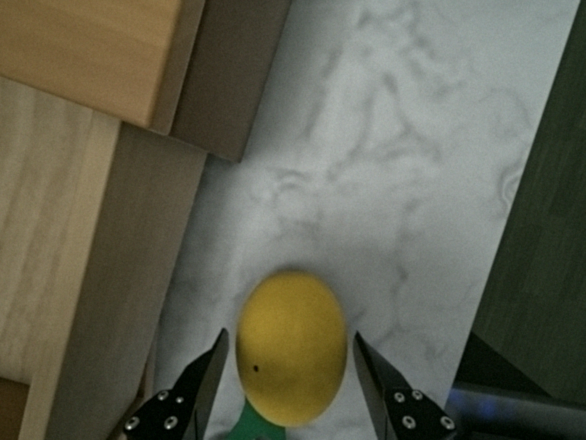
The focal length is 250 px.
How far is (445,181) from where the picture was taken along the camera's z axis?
0.641 ft

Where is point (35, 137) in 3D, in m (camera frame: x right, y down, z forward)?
(-0.160, -0.051, 0.155)

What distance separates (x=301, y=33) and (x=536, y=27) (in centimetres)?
17.0

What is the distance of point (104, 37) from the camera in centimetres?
6.0

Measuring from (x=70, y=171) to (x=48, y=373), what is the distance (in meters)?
0.12

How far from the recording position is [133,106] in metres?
0.06

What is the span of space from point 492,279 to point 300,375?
1399 mm

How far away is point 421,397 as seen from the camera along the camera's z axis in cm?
11.5

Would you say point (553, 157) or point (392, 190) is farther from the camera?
point (553, 157)

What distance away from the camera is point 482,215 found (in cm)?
20.0

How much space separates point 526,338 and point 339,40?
1.68 metres

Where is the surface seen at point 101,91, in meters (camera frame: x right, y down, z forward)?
(-0.048, -0.032, 0.062)

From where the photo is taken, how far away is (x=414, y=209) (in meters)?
0.20

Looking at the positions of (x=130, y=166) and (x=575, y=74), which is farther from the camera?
(x=575, y=74)

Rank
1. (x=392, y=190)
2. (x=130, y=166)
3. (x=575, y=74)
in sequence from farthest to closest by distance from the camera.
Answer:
(x=575, y=74) > (x=392, y=190) > (x=130, y=166)

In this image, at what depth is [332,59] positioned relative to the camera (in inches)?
7.10

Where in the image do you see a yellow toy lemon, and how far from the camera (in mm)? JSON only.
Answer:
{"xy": [299, 384], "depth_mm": 146}

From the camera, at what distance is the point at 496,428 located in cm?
24.8
